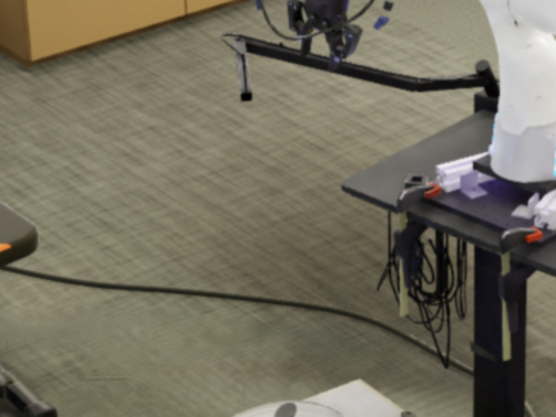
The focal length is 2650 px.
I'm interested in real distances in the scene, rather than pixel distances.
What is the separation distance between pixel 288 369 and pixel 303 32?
1399 millimetres

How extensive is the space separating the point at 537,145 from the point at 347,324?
52.36 inches

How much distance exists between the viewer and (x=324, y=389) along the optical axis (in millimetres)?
5619

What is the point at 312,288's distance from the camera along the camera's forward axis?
601.9 centimetres

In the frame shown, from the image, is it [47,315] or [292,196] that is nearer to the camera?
[47,315]

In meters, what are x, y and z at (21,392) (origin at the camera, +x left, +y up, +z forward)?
(0.539, -0.385, 5.568)

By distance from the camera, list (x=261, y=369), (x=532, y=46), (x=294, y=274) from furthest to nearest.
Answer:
(x=294, y=274) > (x=261, y=369) > (x=532, y=46)

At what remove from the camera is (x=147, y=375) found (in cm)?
570.0

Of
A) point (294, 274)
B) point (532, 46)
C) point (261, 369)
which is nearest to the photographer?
point (532, 46)

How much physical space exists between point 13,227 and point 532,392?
1141 mm

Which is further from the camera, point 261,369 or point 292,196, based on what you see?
point 292,196

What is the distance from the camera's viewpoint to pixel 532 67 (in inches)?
179.52

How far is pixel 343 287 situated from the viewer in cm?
601.9

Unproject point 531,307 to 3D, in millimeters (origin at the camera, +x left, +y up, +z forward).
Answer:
(-564, -221, 5900)

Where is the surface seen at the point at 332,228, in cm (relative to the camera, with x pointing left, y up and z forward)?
(-13.0, -4.7, 628.0)

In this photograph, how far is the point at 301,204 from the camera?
640.0 centimetres

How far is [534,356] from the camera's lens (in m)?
5.71

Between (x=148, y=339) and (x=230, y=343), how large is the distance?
183 millimetres

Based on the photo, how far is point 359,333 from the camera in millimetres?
5827

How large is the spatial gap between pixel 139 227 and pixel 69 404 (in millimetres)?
818

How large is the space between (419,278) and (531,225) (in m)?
0.26

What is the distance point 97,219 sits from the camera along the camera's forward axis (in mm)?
6368

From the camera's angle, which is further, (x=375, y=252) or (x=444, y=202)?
(x=375, y=252)
